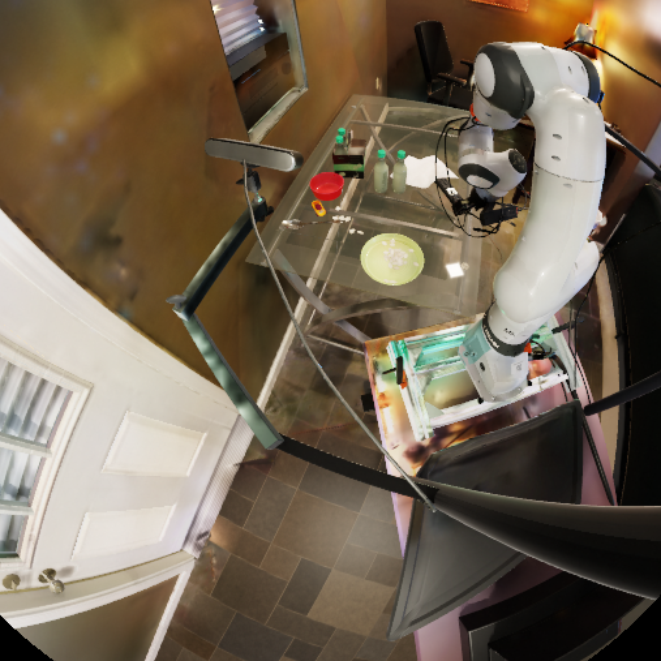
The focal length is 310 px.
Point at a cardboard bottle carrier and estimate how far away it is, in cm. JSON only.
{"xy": [346, 167], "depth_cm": 108.2}
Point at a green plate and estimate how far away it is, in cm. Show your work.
Location: (376, 253)
Edges: (361, 259), (423, 259)
Apparent size = 423 - 361 = 62 px
Actual size ~ 18.5 cm
Depth = focal length * actual size / apparent size = 310 * 18.5 / 62 = 92.5 cm
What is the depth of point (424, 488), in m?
0.305
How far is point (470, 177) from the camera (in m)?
0.693
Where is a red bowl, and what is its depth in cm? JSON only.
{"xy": [321, 188], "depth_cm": 110.6}
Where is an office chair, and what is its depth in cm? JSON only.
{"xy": [434, 56], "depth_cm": 187.6}
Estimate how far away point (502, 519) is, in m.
0.135
